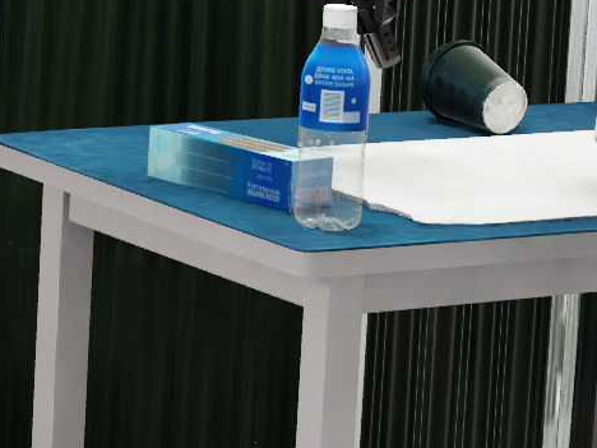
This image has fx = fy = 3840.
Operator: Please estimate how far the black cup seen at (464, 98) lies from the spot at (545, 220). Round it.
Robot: 0.5 metres
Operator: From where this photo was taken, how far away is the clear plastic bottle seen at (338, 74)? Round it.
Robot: 3.5 metres
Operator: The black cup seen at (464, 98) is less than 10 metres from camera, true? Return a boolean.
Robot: true
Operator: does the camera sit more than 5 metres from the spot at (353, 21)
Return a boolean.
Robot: false
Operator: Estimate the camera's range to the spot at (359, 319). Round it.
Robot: 3.5 metres
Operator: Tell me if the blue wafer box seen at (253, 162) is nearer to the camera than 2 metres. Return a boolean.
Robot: false
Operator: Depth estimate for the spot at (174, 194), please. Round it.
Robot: 3.6 metres
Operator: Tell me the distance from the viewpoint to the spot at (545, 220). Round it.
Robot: 3.6 metres
